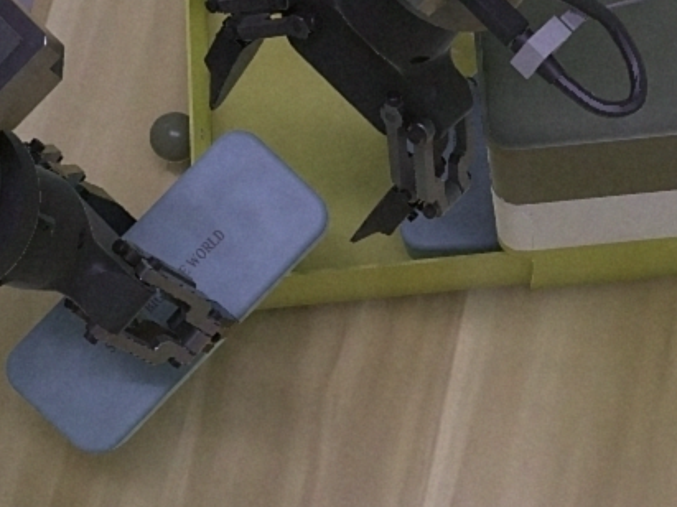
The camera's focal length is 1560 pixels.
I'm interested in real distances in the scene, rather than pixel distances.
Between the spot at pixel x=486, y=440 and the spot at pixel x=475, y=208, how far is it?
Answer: ~12.9 centimetres
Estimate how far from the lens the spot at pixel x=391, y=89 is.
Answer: ~63.7 centimetres
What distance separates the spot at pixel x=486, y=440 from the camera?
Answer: ~86.1 centimetres
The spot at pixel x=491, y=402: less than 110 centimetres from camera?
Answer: yes
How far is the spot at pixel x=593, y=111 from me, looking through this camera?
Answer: ~51.0 centimetres
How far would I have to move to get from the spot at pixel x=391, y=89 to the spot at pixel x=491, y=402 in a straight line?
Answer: ~28.3 centimetres
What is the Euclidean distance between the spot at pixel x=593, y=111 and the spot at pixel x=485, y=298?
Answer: ~38.4 centimetres
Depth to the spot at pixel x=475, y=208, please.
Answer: ~86.5 centimetres
